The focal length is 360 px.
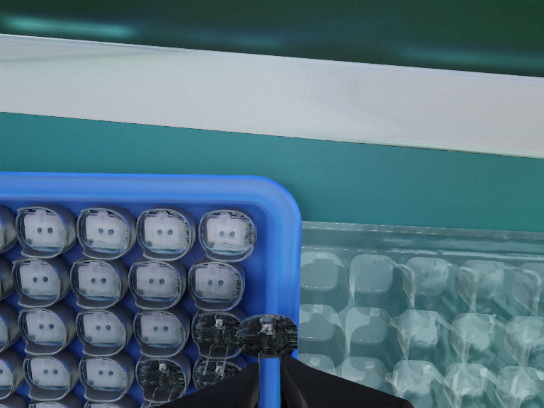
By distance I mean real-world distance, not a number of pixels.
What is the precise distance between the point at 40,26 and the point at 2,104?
0.164 ft

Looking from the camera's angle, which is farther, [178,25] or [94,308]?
[178,25]

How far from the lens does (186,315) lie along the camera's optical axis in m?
0.186

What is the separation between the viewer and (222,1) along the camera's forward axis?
0.204 m

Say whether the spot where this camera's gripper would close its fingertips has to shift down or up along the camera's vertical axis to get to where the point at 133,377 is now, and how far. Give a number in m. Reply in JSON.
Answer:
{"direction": "down", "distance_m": 0.029}

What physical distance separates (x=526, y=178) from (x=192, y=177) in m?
0.179

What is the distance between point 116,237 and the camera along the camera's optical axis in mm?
179

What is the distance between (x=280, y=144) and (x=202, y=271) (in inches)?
3.16

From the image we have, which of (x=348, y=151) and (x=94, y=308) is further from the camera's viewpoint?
(x=348, y=151)

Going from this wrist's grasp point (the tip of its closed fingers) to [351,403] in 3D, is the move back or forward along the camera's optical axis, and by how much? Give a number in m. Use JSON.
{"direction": "back", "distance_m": 0.072}

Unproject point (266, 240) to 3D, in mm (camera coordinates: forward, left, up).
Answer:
(180, 3, -18)

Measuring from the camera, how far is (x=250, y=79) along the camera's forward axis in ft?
0.646

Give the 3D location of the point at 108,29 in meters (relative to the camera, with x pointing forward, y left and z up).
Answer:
(0.209, 0.094, 0.100)

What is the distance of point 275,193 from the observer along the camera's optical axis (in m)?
0.157

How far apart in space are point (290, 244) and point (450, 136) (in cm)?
11.0

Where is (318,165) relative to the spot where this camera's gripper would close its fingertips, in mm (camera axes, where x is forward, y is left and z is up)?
(69, -27, 85)

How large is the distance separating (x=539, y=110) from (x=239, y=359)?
205mm

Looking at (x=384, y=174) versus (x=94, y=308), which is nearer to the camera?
(x=94, y=308)

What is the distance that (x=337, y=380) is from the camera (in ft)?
0.271

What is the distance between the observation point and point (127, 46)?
0.645 ft

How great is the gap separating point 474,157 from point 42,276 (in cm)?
23.4

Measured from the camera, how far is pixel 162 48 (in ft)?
0.643

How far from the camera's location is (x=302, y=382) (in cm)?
8.1

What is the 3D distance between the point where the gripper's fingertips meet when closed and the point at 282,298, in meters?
0.037

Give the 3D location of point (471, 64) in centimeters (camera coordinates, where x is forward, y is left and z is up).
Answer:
(20.4, -11.1, 7.8)
